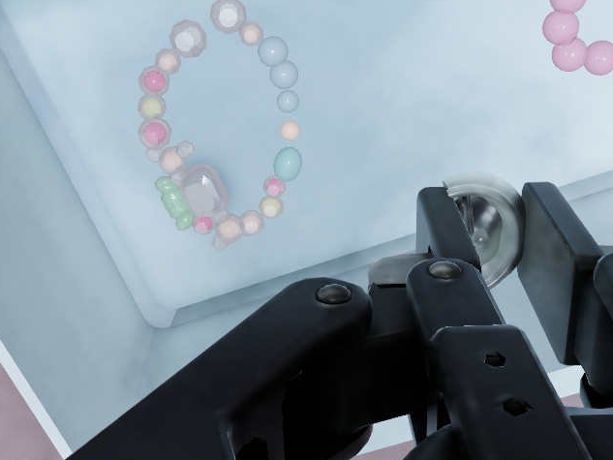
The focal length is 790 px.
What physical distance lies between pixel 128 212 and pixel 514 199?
0.188m

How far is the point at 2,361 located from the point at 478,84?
18.8 cm

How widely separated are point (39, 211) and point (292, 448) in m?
0.177

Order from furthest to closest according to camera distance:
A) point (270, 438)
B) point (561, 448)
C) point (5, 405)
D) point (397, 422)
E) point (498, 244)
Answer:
1. point (5, 405)
2. point (397, 422)
3. point (498, 244)
4. point (270, 438)
5. point (561, 448)

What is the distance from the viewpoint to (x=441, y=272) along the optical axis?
122 millimetres

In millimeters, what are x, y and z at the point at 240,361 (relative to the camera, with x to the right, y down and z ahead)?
(-9, 17, 104)

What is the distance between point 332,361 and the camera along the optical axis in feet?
0.384

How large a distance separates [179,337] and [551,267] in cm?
20.4

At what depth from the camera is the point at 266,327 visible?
11.1 centimetres

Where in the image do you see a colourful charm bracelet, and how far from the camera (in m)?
(198, 184), 0.294 m

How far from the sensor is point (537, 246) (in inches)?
6.07

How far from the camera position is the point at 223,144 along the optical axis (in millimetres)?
300

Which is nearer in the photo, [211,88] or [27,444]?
[211,88]

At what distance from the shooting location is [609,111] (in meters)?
0.298

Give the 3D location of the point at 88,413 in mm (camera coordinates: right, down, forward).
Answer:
(-72, 61, 262)

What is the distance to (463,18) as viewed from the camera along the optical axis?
0.922 feet

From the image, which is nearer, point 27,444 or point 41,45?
point 41,45

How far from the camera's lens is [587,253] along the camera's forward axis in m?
0.132
